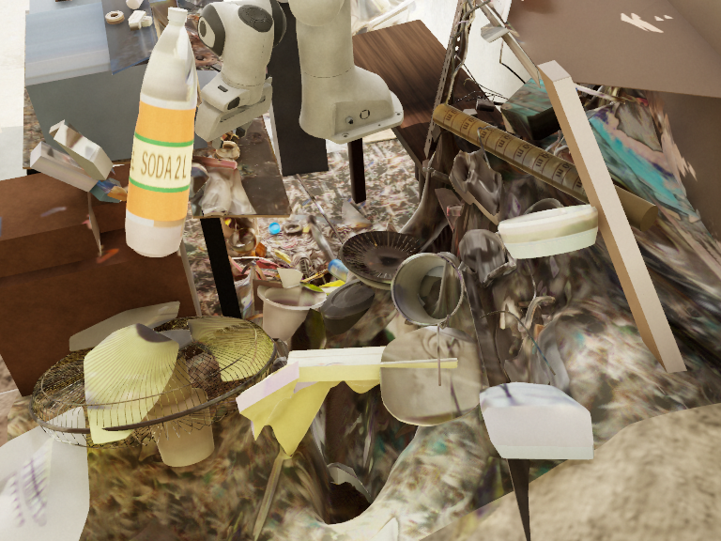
> If you measured from the camera, would the yellow electric fan at (x=133, y=378) or pixel (x=236, y=197) be closer?
The yellow electric fan at (x=133, y=378).
> Using depth, how far is the yellow electric fan at (x=133, y=378) from the soda bottle at (x=171, y=62)?
About 56 centimetres.
> Camera distance of the soda bottle at (x=171, y=62)?
About 164 centimetres.
> Estimate depth: pixel (x=549, y=401).
About 144 centimetres.
> Straight-line distance, the dark slotted disc at (x=365, y=250) to the metal cylinder at (x=426, y=267)?
About 20 centimetres.
> Which one's nearer, pixel (x=131, y=234) or pixel (x=285, y=1)?
Pixel (x=131, y=234).
